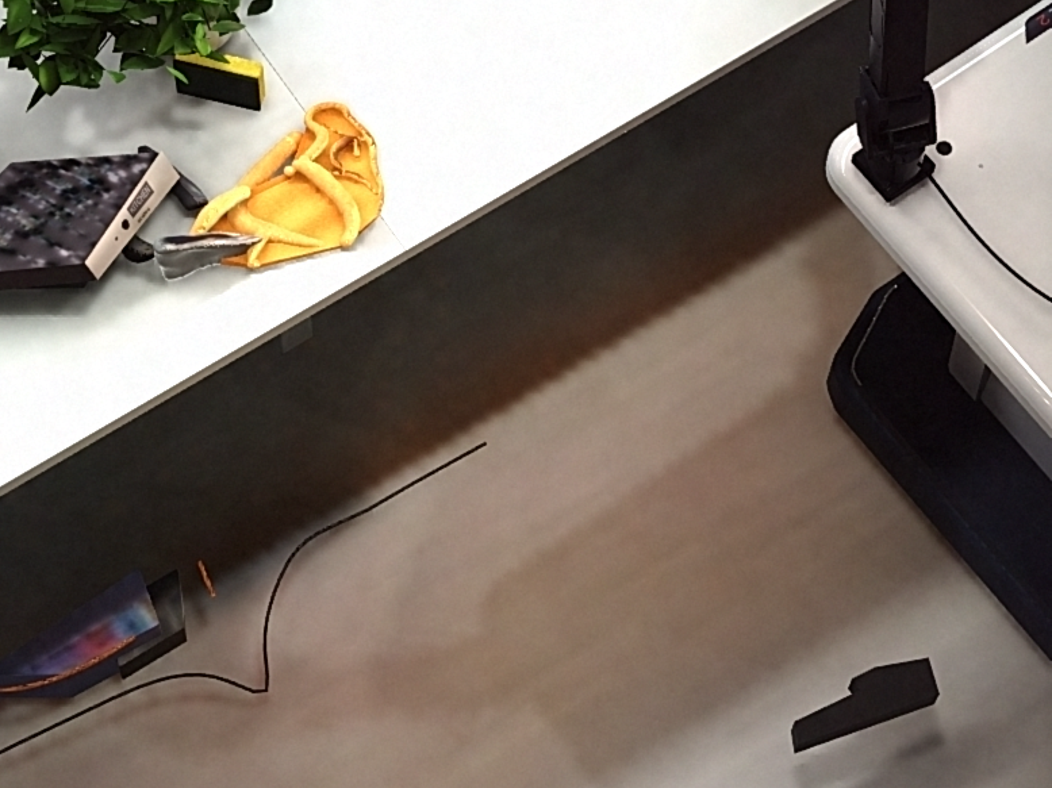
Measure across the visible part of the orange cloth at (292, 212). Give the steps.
True span ≈ 22.2 cm
Endpoints: (236, 266), (373, 136)
Span in the image = √((373 − 236)² + (266 − 136)²) = 189 px
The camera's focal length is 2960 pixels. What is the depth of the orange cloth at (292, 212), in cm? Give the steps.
Distance from the camera = focal length × true span / span in the image = 2960 × 22.2 / 189 = 347.7 cm
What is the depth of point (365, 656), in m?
3.92
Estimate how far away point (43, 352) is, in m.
3.28
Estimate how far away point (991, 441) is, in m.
3.88
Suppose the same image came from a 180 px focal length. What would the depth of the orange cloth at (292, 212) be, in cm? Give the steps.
Distance from the camera = focal length × true span / span in the image = 180 × 22.2 / 189 = 21.1 cm
